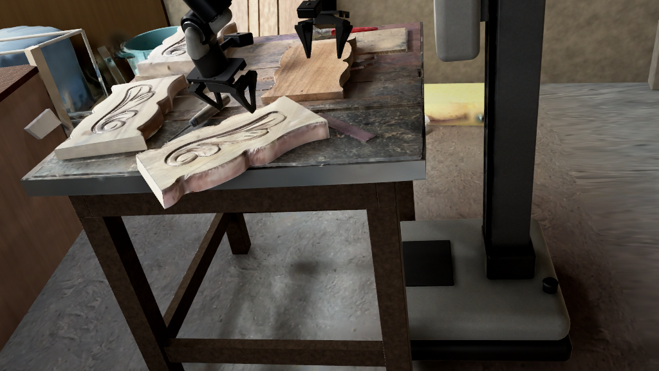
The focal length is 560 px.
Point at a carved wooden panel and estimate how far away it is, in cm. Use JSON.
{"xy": [217, 161], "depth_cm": 100.8}
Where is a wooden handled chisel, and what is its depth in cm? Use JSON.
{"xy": [199, 116], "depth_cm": 121.5}
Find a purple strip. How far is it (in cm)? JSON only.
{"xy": [345, 126], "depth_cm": 112.3}
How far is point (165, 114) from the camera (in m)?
1.305
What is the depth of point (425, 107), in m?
2.789
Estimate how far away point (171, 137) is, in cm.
120.1
